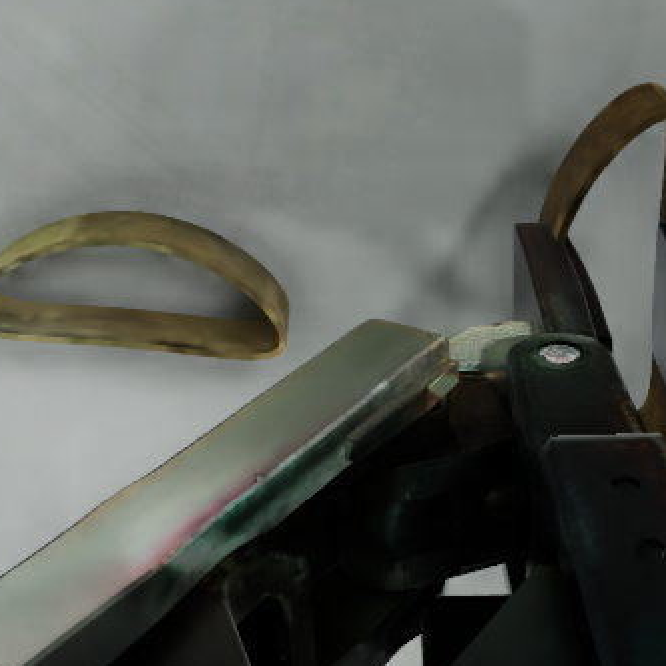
(1) Depth reading at the point at (553, 308)? A rough figure will do. Tell me briefly.
Solution: Roughly 14 cm.
(2) Depth reading at the brown band @ (657, 100)? A rough figure will do. Tell me briefly.
Solution: Roughly 15 cm.
(3) Depth reading at the point at (479, 114)? A rough figure will do. Tell me briefly.
Solution: Roughly 19 cm.
(4) Depth reading at the point at (481, 42)? A rough figure will do. Tell me briefly.
Solution: Roughly 19 cm.
(5) Depth reading at the point at (116, 74)? A rough figure will do. Tell me briefly.
Solution: Roughly 19 cm.
(6) Depth reading at the point at (501, 417)? A rough figure will do. Tell me briefly.
Solution: Roughly 13 cm.
(7) Distance of the point at (375, 399) from the lens? A rough figure will do. Tell me briefly.
Solution: About 11 cm.
(8) Depth to the point at (365, 256), please. A rough figure will do. Tell me briefly.
Solution: 20 cm.
